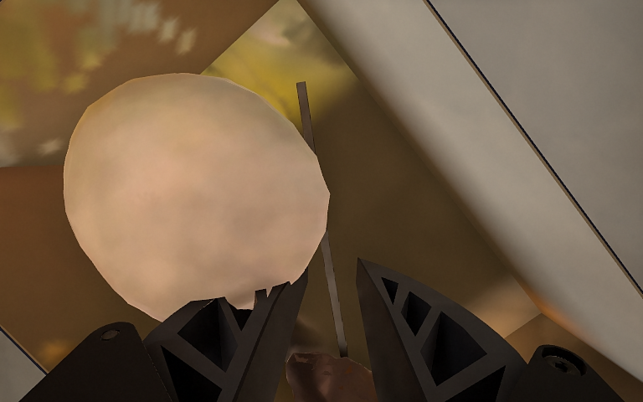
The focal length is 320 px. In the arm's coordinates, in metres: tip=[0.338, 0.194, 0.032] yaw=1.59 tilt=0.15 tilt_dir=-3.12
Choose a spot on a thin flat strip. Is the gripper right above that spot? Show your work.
Thin flat strip: at (338, 325)
Going straight down, the gripper lands at: (330, 272)
Offset right in the image ≈ 0.004 m
Offset up in the image ≈ -0.023 m
Image right, in the arm's axes = (cos(yaw), sin(yaw)) = (cos(1.59), sin(1.59)) = (-0.019, 1.000)
Image up, in the arm's axes = (-sin(yaw), cos(yaw)) = (-1.000, -0.019)
Move = offset right × image right + offset up × image up = 0.004 × (-0.019, 1.000) + (-0.023) × (-1.000, -0.019) = (0.023, 0.004) m
Target = tip + move = (0.338, 0.194) + (0.023, 0.004) = (0.361, 0.198) m
Distance to move = √(0.023² + 0.004²) = 0.023 m
Lined up (within 0.02 m)? 0.023 ≥ 0.02, so no
